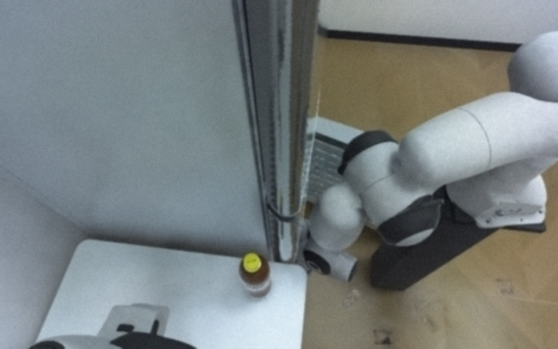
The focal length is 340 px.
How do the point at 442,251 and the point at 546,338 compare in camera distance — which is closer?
the point at 442,251

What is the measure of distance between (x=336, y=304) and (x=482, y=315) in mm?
630

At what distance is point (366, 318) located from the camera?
1.468 m

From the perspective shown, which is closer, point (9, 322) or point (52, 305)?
point (9, 322)

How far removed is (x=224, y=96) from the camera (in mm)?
371

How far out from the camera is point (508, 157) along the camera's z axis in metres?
0.512

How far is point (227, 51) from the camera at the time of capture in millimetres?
315

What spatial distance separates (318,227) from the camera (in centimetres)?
66.4

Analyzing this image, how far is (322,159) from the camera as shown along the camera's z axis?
1.280m

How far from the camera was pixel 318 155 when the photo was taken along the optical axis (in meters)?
1.278

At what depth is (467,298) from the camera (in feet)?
4.936

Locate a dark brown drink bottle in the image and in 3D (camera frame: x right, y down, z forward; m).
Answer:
(260, 290), at (-0.041, 0.254, 0.749)

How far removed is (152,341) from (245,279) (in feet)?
1.091

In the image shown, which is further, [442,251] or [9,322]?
[442,251]

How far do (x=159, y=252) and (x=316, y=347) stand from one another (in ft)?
2.897

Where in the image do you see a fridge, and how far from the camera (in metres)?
(297, 42), 0.271 metres

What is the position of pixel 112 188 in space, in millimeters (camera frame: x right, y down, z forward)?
(-312, 25, 639)

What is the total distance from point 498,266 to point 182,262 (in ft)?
4.785

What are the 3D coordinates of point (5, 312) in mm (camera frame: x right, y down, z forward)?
(-572, 289, 712)
